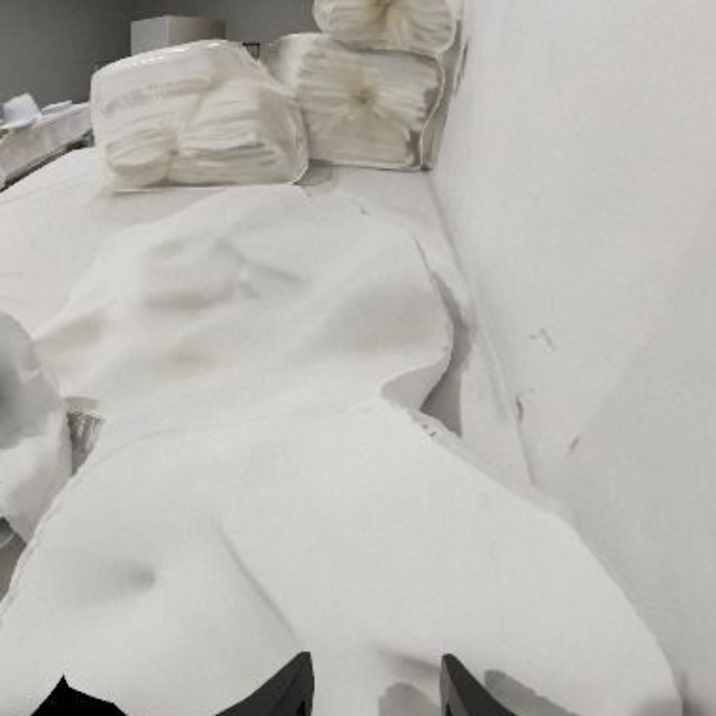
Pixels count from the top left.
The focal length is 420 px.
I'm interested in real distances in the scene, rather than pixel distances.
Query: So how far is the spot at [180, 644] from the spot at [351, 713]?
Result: ~67 mm
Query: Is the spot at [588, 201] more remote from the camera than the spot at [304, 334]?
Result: no
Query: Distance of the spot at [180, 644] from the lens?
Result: ~123 mm
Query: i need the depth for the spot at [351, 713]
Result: ~112 mm
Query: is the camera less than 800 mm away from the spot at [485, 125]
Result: yes
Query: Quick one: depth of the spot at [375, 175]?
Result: ~1004 mm
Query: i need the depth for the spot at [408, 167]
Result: ~1068 mm
